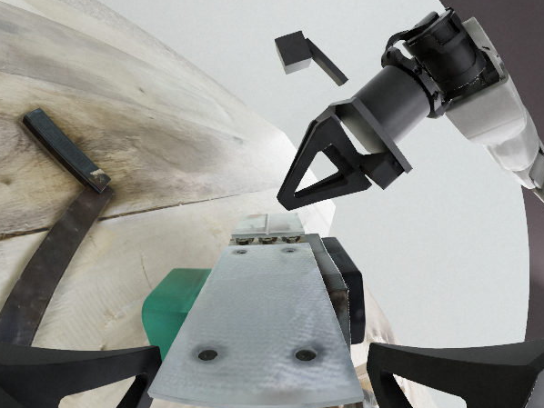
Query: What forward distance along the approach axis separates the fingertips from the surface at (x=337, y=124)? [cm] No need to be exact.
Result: 9 cm
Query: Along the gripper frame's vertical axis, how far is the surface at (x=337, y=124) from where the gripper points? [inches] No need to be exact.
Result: 5 in up
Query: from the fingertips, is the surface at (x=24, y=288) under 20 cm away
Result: Yes
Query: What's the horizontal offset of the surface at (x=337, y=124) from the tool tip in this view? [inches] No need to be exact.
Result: 2 in to the right
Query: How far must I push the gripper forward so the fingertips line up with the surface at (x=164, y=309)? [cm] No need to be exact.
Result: 5 cm
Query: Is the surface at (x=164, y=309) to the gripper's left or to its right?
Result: Left
